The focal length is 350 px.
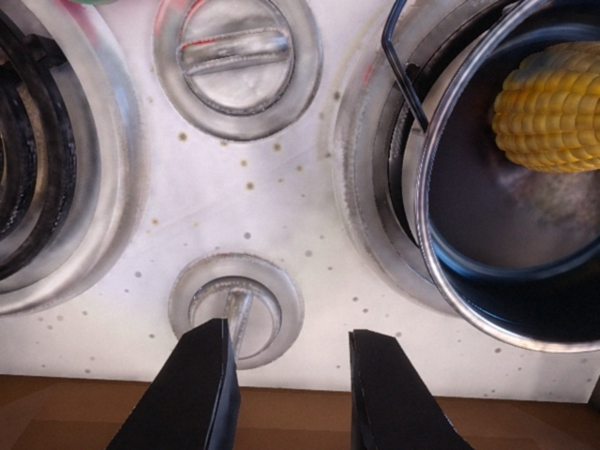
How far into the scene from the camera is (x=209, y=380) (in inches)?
2.60

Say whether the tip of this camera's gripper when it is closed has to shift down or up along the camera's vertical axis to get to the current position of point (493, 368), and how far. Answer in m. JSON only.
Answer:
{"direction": "down", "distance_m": 0.030}

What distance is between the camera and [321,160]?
0.127 m

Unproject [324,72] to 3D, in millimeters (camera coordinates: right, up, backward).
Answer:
(8, 52, -118)

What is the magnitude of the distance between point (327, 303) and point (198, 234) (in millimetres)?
59

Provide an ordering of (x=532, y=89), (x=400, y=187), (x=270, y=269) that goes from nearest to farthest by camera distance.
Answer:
1. (x=532, y=89)
2. (x=400, y=187)
3. (x=270, y=269)

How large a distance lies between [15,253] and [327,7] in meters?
0.130

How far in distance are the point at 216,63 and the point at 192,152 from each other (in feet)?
0.117

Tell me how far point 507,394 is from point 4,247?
22.1 cm

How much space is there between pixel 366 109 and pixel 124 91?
0.252 feet

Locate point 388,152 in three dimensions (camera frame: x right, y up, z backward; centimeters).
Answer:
(2.8, 2.3, -11.1)

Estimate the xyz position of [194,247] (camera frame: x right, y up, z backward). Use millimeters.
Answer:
(-41, -9, -136)

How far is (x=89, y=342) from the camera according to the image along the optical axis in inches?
5.80

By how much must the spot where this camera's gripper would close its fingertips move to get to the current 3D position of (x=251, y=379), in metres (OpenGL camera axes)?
(-0.020, -0.034, -0.069)

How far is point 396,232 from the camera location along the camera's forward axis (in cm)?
13.1

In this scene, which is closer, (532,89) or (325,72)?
(532,89)

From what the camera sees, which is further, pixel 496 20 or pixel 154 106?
pixel 154 106

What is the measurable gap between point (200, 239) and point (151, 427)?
8.4 cm

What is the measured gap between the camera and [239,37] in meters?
0.096

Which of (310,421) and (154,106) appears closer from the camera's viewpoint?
(154,106)

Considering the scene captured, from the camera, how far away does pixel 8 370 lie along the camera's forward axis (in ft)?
0.493

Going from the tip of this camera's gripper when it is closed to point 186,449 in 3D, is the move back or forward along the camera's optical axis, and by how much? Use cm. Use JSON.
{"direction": "back", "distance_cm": 3.4}

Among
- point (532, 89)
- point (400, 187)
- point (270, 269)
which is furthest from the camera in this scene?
point (270, 269)

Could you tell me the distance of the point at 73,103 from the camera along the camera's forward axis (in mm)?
114

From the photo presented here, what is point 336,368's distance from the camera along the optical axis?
15.6 centimetres

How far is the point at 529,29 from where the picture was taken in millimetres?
98

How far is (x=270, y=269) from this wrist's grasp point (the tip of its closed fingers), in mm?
51
